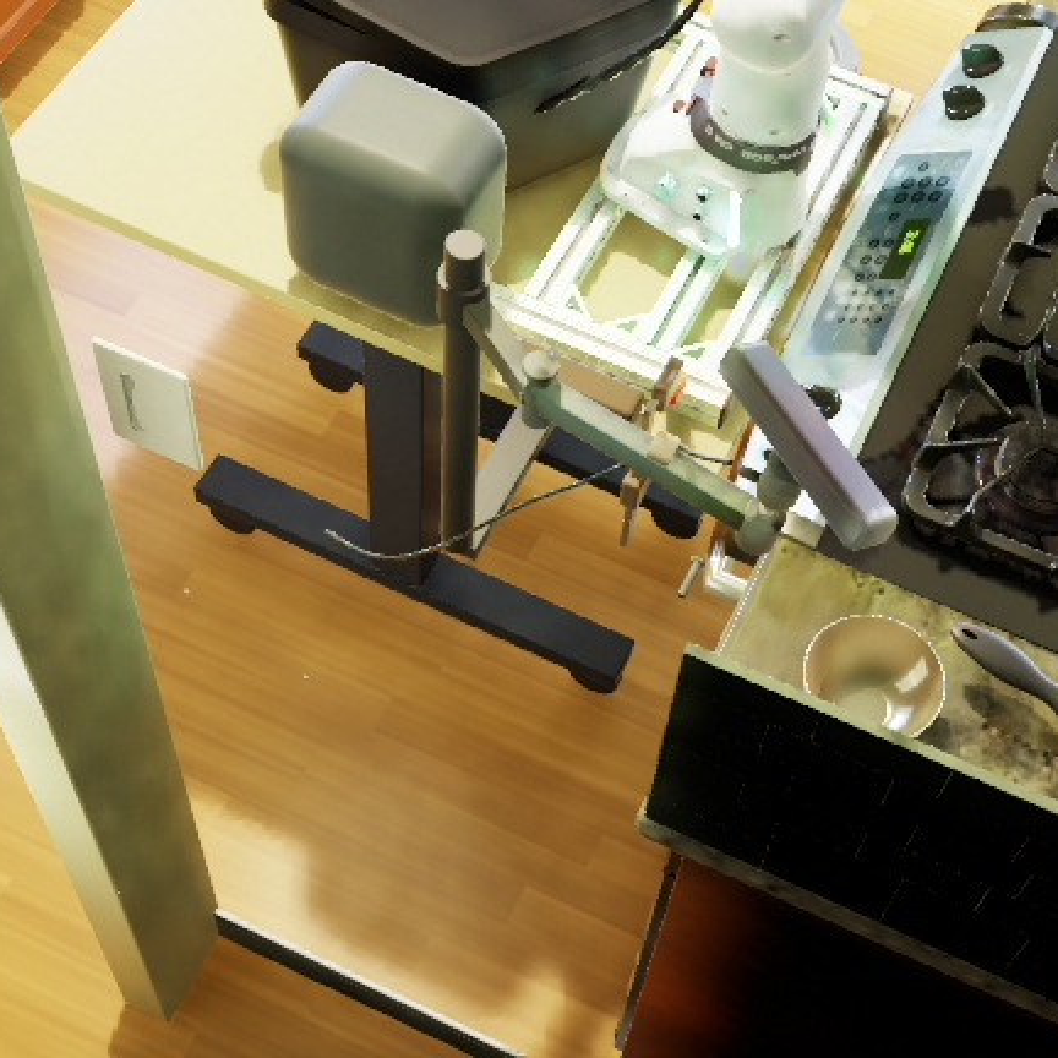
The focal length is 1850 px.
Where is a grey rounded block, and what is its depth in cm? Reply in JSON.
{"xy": [361, 175], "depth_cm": 173.7}
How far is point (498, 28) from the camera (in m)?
1.83
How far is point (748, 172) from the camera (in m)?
1.86
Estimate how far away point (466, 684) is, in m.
2.62
